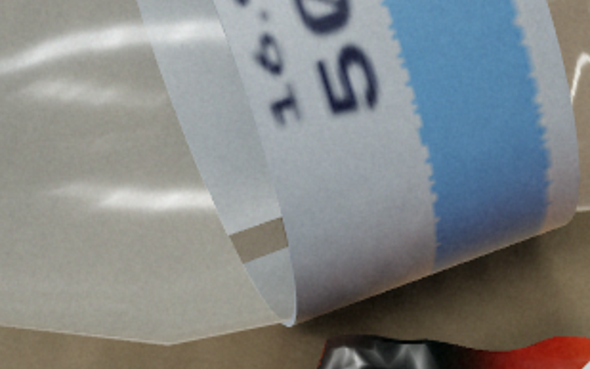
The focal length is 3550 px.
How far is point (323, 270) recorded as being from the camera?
366 millimetres

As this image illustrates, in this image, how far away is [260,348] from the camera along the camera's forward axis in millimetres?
393

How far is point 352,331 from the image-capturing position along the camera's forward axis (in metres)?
0.392

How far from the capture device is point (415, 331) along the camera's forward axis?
391mm

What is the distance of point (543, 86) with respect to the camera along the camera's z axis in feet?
1.180

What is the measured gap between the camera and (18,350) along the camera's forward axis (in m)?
0.397

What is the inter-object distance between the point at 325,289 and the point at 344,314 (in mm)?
25

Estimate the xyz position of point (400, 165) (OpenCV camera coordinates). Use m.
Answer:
(0.011, -0.002, 0.359)

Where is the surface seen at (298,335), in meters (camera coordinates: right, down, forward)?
(0.000, 0.017, 0.393)

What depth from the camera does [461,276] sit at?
39.6 centimetres

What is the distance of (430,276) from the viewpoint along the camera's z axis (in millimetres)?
397

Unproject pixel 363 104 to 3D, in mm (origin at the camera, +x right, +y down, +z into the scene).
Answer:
(7, -8, 355)

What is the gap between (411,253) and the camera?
0.370m
